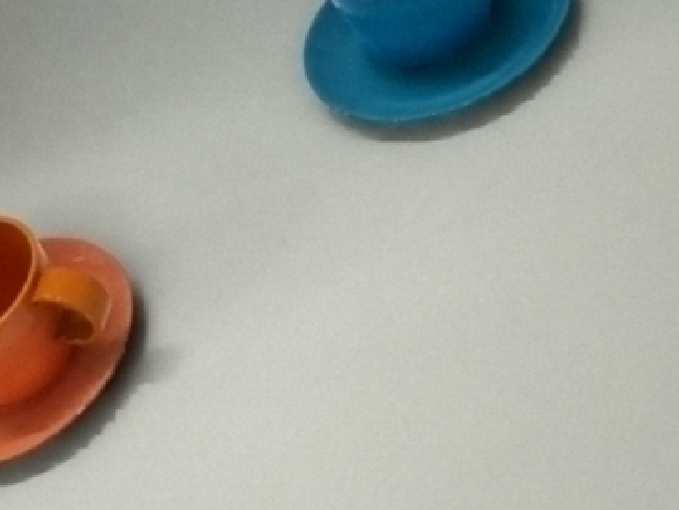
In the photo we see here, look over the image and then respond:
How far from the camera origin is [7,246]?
0.48 metres

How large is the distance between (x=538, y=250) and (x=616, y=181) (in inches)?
1.30

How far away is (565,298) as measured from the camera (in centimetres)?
42.7

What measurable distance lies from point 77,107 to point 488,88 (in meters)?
0.18

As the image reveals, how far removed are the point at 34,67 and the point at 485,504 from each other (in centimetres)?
31.0

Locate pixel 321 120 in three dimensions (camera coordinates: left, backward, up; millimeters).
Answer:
(7, -515, 49)

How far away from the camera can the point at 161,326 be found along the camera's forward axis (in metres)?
0.48

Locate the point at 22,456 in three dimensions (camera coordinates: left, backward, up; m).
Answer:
(0.105, -0.461, -0.067)

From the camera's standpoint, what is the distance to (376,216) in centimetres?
47.5

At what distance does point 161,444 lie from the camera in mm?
444

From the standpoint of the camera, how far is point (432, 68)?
1.656 feet

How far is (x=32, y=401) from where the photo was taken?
0.47 m

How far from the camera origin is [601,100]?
473 mm

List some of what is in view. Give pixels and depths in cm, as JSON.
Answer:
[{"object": "orange toy mug", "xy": [12, 309], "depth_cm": 43.9}, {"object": "blue toy mug", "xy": [422, 17], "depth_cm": 48.1}]
